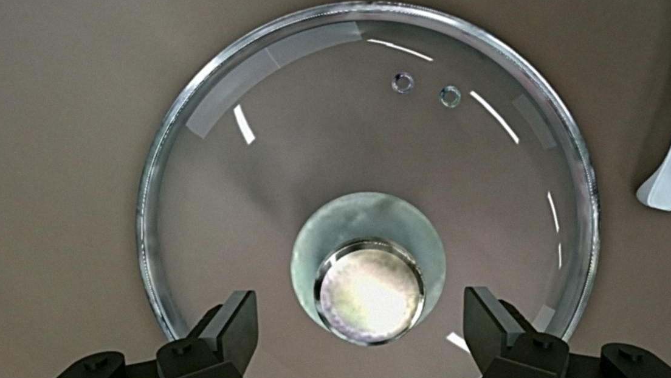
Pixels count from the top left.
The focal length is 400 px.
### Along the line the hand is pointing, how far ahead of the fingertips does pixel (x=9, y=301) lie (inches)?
Estimated 3.0 inches.

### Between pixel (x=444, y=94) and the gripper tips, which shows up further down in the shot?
In the shot, the gripper tips appear further down.

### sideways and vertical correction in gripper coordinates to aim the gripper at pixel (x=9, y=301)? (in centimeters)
You'd move 20.1 centimeters left and 3.0 centimeters down.

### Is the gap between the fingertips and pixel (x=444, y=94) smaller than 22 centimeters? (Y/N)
Y

